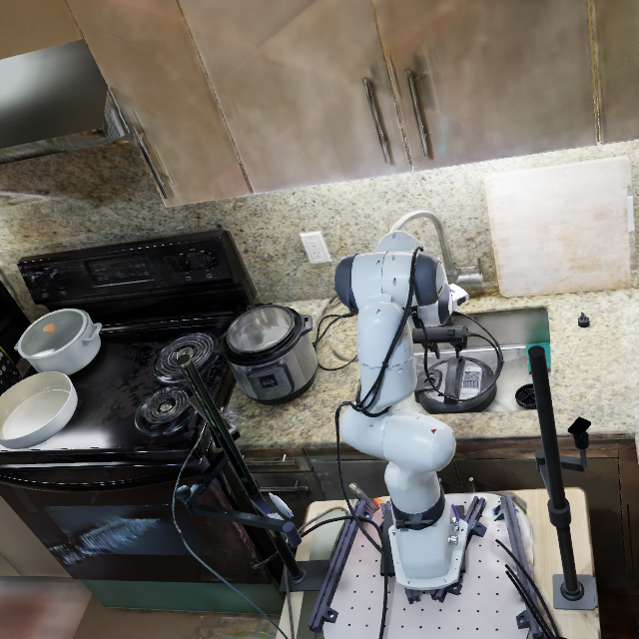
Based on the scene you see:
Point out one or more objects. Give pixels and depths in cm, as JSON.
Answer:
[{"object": "cabinet door", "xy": [182, 147], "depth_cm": 185.4}, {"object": "cutting board", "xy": [534, 225], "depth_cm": 208.6}, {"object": "pale pot", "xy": [77, 355], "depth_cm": 239.8}, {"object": "pale pan", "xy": [50, 402], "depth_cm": 235.9}]

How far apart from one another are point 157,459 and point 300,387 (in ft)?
1.441

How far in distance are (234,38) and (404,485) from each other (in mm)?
1020

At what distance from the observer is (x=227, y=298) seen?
2458 millimetres

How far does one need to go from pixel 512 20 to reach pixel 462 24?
97mm

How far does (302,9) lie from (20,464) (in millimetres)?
1546

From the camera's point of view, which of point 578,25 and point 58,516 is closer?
point 578,25

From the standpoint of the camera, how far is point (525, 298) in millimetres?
2208

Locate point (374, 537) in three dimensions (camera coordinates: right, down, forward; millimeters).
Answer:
(133, 525, 1831)

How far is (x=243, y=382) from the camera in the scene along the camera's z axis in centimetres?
212.0

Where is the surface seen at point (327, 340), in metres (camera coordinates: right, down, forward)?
(0.026, 0.065, 2.317)

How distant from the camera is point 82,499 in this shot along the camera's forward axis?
90.58 inches

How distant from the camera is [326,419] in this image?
2.064 m

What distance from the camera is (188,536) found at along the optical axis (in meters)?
2.325

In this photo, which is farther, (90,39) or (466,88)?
(90,39)

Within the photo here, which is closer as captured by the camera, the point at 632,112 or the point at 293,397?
the point at 632,112

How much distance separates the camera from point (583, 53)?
4.944 ft

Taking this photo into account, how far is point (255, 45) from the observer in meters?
1.640
